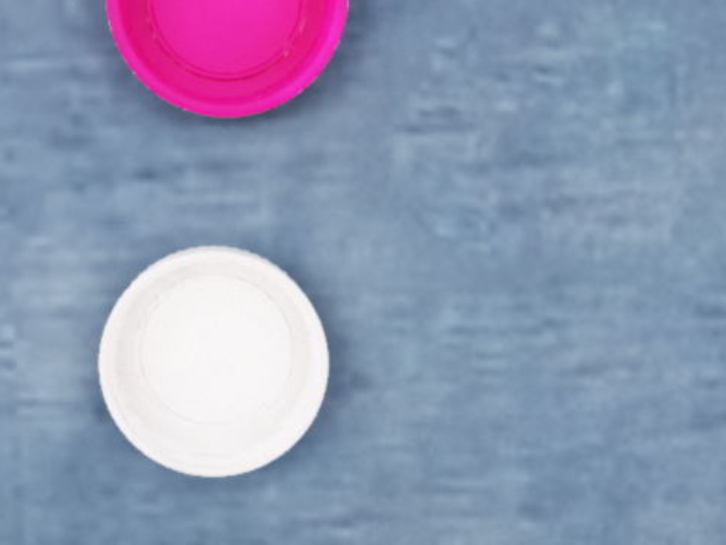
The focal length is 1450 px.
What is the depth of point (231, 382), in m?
0.22
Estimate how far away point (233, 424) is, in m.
0.22
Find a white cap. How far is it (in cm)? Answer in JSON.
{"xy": [174, 372], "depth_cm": 21.6}
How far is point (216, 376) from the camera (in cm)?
21.6
